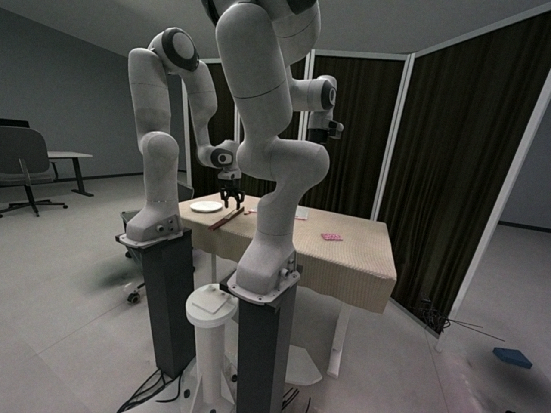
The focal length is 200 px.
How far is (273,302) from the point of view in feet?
1.587

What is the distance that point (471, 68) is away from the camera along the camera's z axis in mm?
1018

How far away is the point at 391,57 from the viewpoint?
50.91 inches

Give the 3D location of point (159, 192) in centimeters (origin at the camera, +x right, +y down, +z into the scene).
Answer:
(-42.8, -5.0, 73.2)

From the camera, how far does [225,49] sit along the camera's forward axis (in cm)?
30.8

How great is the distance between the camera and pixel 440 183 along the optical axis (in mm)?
1168

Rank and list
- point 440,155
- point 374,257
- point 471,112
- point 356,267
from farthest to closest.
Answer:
point 440,155, point 471,112, point 374,257, point 356,267

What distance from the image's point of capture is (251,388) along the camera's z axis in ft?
2.301

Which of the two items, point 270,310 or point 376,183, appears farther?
point 376,183

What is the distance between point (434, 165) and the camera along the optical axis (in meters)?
1.192

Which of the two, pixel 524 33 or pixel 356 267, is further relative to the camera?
pixel 524 33

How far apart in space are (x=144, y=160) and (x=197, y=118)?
0.960 feet

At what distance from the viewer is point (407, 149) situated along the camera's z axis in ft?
4.376

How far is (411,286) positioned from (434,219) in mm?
487

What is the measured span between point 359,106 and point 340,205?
0.725 metres

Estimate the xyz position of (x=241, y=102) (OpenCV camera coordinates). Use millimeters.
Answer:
(-63, -191, 366)

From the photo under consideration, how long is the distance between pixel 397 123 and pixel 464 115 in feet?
1.233
